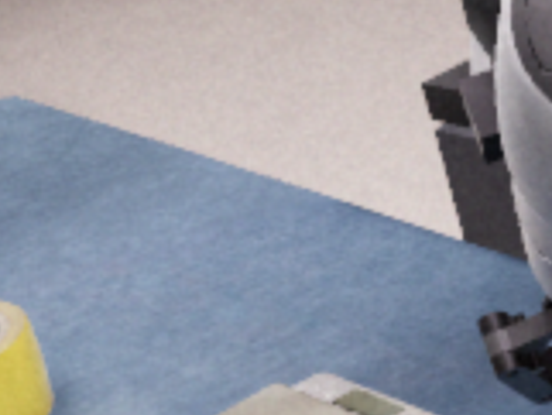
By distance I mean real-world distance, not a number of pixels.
The Euclidean distance from the spot at pixel (15, 368) to the spot at pixel (502, 224) measures 1.2 feet.
Seen from the camera, of the spot at pixel (348, 399) and the spot at pixel (18, 162) the further one is the spot at pixel (18, 162).
From the viewpoint of this photo, the spot at pixel (108, 406) is 3.9 feet away.
As the crow flies, the spot at pixel (111, 348) to the spot at pixel (108, 406) is 0.2 feet.
Measured in 3D, the distance from the spot at pixel (348, 399) to the spot at pixel (142, 159) is 1.5 feet.
The spot at pixel (502, 224) is at a depth of 4.6 feet.
The photo places the spot at pixel (142, 159) at a depth of 4.9 feet.
